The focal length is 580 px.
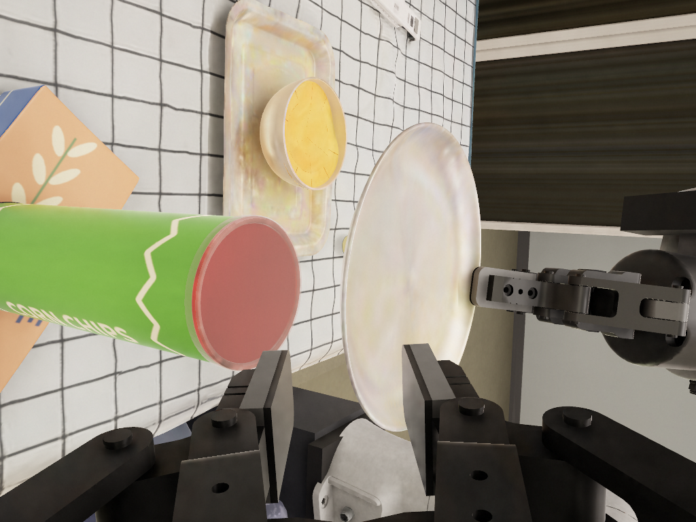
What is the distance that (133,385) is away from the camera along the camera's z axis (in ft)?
1.645

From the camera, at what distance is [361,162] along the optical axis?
0.796 metres

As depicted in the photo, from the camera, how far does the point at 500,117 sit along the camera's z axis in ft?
4.782

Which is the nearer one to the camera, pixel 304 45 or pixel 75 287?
pixel 75 287

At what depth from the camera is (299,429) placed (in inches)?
30.34

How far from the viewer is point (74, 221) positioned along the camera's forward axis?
0.286m

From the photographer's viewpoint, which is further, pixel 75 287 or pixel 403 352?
pixel 75 287

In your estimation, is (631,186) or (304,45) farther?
(631,186)

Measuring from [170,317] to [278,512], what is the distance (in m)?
0.502

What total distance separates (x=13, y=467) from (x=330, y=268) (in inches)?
16.77

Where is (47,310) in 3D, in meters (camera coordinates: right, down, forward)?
(-0.152, 0.025, 0.291)

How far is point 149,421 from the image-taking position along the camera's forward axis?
1.712 feet

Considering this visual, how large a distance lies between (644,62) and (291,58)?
3.023 ft

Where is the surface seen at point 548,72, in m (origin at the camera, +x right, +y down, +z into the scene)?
(0.464, -0.436, 1.329)

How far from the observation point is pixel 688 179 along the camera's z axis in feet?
4.403

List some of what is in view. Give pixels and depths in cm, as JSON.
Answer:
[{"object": "round plate", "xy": [409, 193], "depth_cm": 26.1}]

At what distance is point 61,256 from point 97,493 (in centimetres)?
20.9

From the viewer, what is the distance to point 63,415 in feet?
1.467
